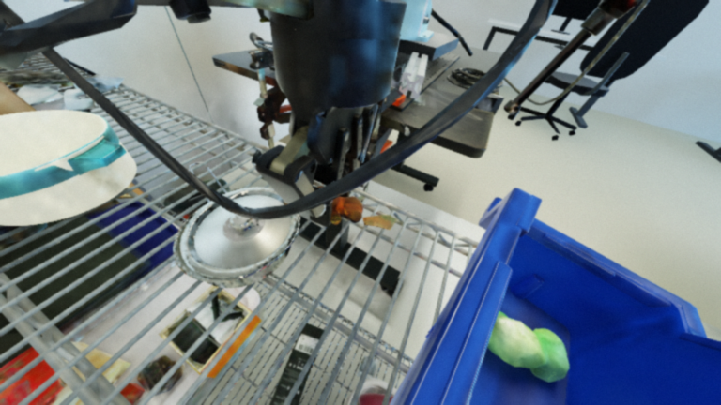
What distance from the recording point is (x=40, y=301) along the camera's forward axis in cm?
47.0

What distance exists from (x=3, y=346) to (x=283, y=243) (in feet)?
2.349

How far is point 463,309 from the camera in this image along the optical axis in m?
0.066

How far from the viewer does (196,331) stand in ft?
1.527

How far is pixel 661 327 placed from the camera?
0.141m

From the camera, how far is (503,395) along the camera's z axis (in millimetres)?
154

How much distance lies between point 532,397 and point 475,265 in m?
0.166

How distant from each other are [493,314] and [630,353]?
0.178m

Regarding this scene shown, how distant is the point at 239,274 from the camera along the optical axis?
0.535ft

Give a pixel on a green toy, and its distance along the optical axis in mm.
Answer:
(543,343), 158 mm

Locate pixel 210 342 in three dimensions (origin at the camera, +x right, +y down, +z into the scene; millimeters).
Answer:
(-322, 302, 454)

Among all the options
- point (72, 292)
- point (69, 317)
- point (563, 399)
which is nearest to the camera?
point (563, 399)

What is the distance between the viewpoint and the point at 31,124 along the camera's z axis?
0.231 meters

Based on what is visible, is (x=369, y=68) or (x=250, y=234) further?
(x=250, y=234)

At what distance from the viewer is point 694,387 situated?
11.0cm

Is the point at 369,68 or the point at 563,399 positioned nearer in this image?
the point at 369,68

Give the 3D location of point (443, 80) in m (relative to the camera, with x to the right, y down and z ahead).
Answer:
(0.213, -0.315, 0.543)

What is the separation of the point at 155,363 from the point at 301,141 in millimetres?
643
